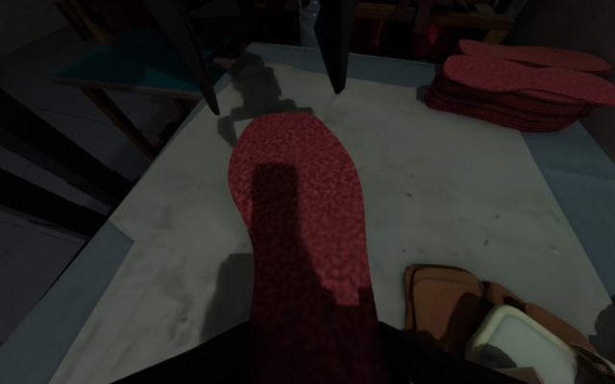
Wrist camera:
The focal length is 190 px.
If I'm looking through this camera, how far away is the insole at column 538, row 95? Tell me briefly.
11.1 inches from the camera.
What distance separates the spot at column 172, row 82 from the camera? Answer in a sentence.
I'd say 24.5 inches.
What's the additional depth of the spot at column 420, row 169 compared with the spot at column 180, row 200? Answer in a sentence.
It's 1.5 inches farther away.
distance camera the spot at column 83, row 309
Answer in a sentence.
It's 7.0 inches away.
How far from the camera would you say the spot at column 593, row 83 is? Tell me briefly.
Roughly 11.3 inches from the viewpoint.
Depth-wise, which is further back, the spot at column 76, row 75 or the spot at column 157, row 50? Tell me briefly.
Looks like the spot at column 157, row 50.
